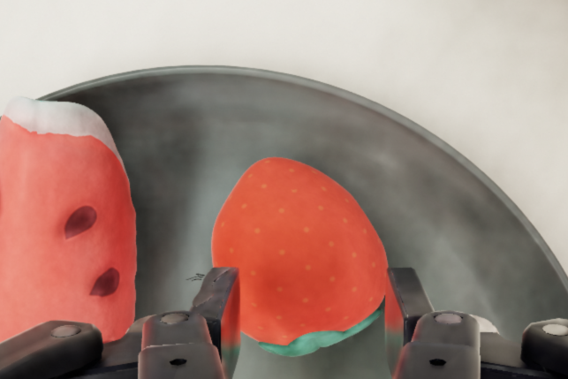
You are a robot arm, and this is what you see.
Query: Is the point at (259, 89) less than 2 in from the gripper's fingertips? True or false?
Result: False.
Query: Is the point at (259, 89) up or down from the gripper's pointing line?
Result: up
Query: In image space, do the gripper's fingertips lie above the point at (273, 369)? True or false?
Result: True.
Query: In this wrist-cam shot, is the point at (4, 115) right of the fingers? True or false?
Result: False.
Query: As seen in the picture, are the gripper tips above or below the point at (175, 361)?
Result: Above.
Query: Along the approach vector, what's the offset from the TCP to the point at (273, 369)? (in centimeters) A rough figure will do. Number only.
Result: 6
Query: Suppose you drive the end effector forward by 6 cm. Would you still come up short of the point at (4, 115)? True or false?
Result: False.
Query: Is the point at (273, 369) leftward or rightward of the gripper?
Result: left
